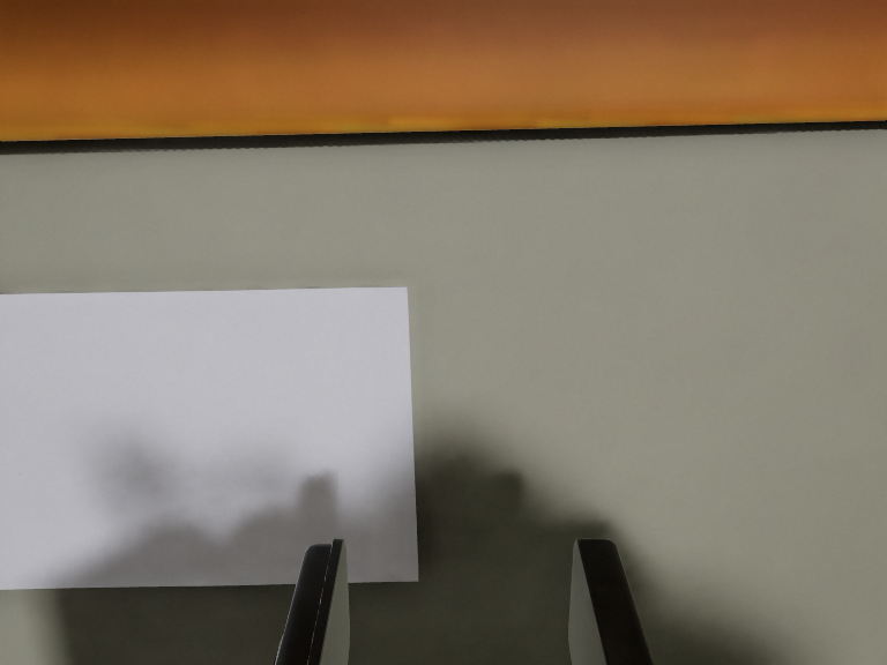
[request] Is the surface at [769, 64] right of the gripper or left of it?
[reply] Right
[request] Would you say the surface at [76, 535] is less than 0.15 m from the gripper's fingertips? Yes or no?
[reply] Yes
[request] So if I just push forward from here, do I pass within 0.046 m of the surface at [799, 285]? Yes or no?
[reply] No
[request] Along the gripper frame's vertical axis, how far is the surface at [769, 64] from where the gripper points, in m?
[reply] 0.080 m up
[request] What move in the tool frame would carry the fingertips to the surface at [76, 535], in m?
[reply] 0.086 m left, 0.022 m down, 0.049 m forward
